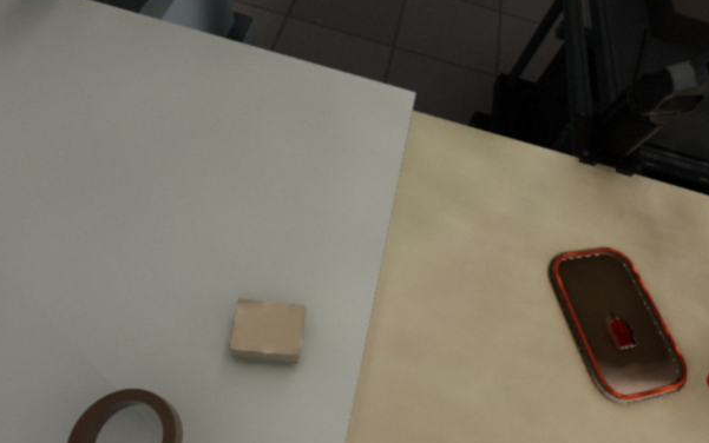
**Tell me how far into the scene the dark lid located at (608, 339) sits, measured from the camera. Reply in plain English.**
The dark lid located at (608, 339) has a depth from the camera of 622 mm.

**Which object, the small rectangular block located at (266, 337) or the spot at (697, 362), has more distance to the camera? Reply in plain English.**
Out of the small rectangular block located at (266, 337) and the spot at (697, 362), the one further from the camera is the spot at (697, 362).

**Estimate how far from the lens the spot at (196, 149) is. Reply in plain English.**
Seen from the camera, the spot at (196, 149) lies at a depth of 658 mm.

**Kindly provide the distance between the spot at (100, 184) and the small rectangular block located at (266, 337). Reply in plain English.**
The real-world distance between the spot at (100, 184) and the small rectangular block located at (266, 337) is approximately 331 mm.

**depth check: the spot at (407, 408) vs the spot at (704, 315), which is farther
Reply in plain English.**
Of the spot at (407, 408) and the spot at (704, 315), the one sitting further away is the spot at (704, 315).

